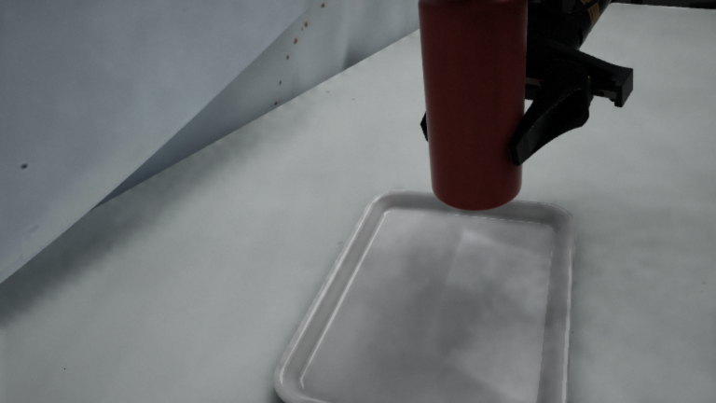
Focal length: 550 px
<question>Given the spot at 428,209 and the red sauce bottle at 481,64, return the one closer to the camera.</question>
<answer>the red sauce bottle at 481,64</answer>
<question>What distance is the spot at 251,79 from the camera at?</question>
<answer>0.747 m</answer>
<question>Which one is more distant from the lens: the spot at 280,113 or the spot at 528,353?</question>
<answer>the spot at 280,113</answer>
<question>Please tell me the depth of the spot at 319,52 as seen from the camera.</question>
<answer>0.835 m</answer>
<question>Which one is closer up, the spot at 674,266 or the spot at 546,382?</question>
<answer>the spot at 546,382</answer>
